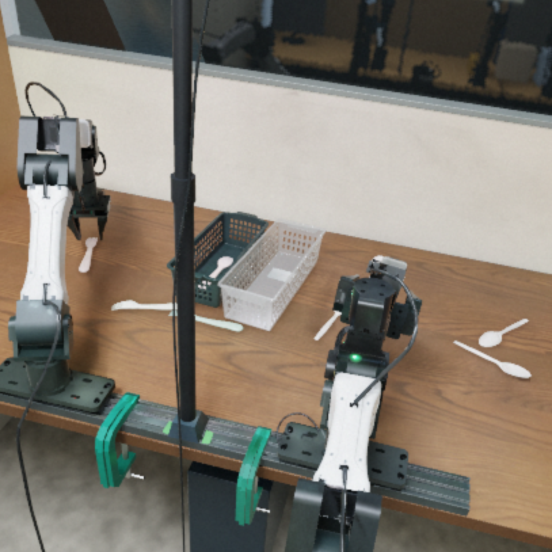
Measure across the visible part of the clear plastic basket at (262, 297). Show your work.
Real size ≈ 14.3 cm
Edges: (245, 253), (298, 288)
Apparent size = √((298 - 245)² + (288 - 253)²) = 64 px
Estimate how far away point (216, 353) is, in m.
1.115
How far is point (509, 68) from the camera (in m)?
1.295
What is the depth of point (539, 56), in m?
1.269
